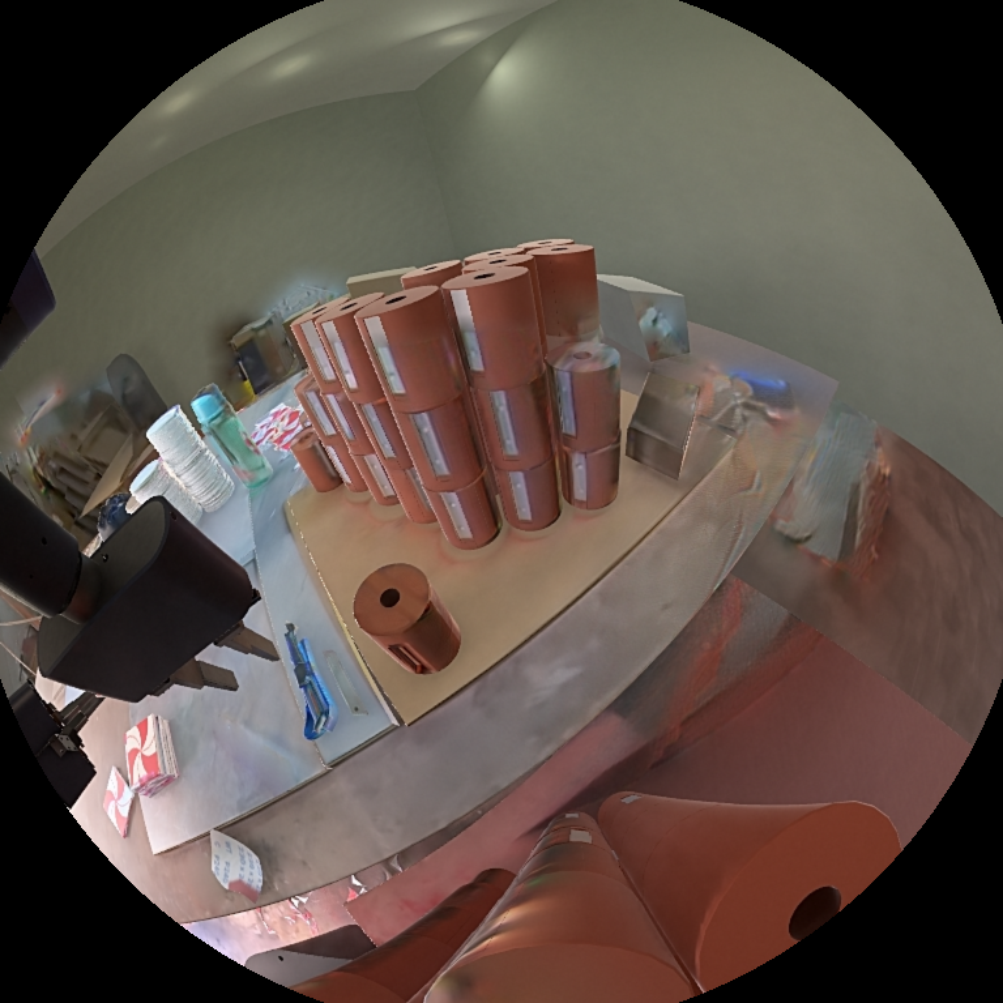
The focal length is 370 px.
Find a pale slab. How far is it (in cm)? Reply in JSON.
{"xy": [310, 611], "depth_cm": 43.4}
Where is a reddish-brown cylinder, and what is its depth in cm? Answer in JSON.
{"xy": [516, 415], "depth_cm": 34.3}
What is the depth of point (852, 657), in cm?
41.9
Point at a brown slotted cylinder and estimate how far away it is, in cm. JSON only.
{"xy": [423, 631], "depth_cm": 30.5}
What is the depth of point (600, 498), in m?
0.45
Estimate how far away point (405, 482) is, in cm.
44.9
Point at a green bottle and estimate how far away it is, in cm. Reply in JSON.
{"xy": [244, 464], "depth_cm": 62.7}
